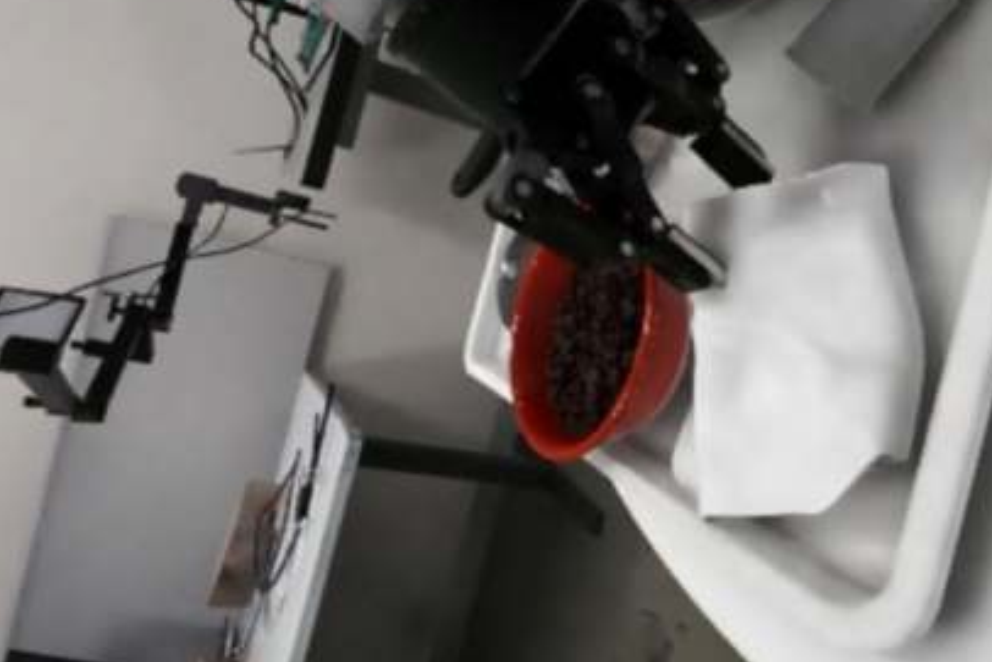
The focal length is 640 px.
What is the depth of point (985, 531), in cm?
21.8
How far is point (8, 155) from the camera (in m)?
1.55
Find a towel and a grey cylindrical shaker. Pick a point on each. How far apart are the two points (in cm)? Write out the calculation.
Towel: at (819, 313), depth: about 25.0 cm
Grey cylindrical shaker: at (856, 67), depth: about 26.9 cm
Offset in the image plane: about 10.5 cm
Depth offset = 26.9 - 25.0 = 1.9 cm
Distance = sqrt(offset in the image plane^2 + depth offset^2) = sqrt(10.5^2 + 1.9^2) = 10.7 cm
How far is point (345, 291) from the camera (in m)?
1.87
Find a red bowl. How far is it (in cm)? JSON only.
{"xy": [536, 313], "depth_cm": 46.4}
